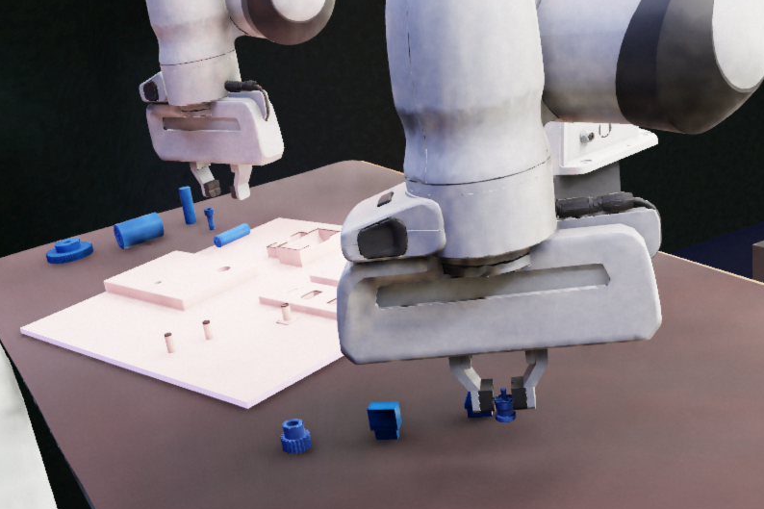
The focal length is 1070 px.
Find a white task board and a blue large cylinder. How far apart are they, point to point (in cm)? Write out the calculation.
White task board: at (280, 285), depth ≈ 109.7 cm
Blue large cylinder: at (141, 224), depth ≈ 138.4 cm
Difference across the image ≈ 20.3 cm
Depth difference = 138.4 - 109.7 = 28.7 cm
Distance = √(difference across the image² + depth difference²) = √(20.3² + 28.7²) = 35.2 cm
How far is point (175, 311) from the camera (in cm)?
111.0
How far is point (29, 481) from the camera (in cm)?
202.8
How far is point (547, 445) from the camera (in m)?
0.73
